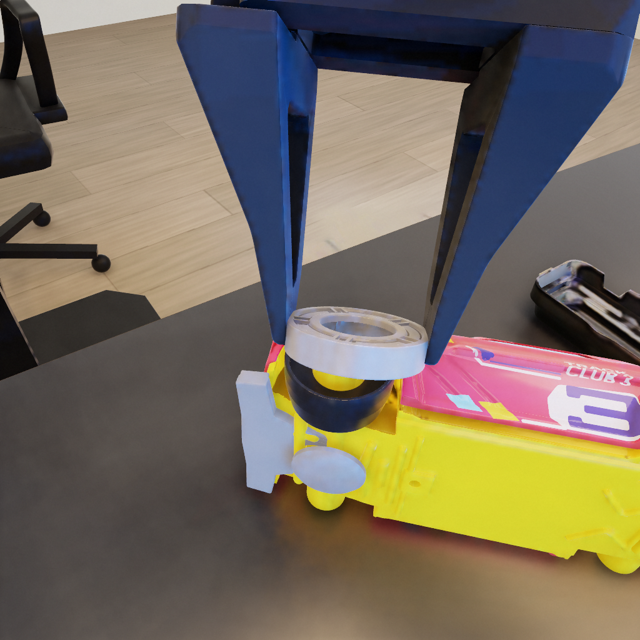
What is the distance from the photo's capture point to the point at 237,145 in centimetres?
11.1

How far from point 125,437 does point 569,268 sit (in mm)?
315

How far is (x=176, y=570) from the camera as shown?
24.8cm

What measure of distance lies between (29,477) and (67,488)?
0.88 inches

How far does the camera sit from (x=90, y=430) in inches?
11.77

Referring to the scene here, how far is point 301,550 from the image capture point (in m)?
0.256

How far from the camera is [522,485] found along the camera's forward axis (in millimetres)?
213

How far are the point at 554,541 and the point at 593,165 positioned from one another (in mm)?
433

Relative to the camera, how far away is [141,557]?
0.824 ft

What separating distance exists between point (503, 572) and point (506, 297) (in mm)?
201

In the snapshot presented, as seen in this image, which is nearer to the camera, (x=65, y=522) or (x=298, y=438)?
(x=298, y=438)

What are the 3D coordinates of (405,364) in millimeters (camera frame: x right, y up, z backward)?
(21, -11, -131)

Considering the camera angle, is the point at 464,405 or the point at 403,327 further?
the point at 464,405

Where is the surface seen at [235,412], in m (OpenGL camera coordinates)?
(-0.049, -0.054, -0.312)

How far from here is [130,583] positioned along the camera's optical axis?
9.56 inches

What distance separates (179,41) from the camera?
0.101 meters

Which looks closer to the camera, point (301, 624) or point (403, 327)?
point (403, 327)

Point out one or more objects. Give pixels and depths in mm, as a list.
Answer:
- black wheel (303,390): 192 mm
- grey hubcap (353,346): 126 mm
